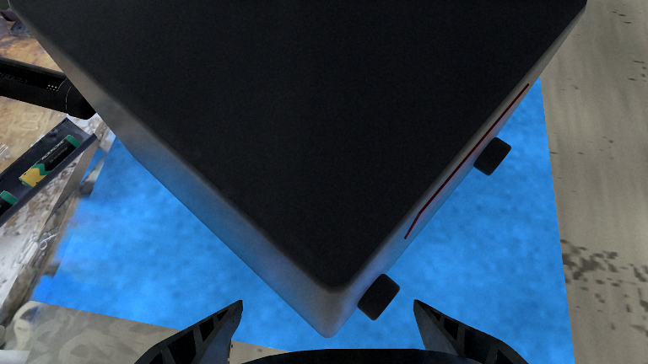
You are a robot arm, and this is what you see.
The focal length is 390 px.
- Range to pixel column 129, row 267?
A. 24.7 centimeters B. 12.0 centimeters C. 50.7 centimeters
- A
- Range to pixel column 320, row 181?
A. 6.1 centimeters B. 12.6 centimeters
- B
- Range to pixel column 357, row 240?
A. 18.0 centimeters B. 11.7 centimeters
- B
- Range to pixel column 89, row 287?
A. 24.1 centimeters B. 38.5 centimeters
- A
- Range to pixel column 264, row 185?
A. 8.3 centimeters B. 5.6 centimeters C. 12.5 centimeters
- C
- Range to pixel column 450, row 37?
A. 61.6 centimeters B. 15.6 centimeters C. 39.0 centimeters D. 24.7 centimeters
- B
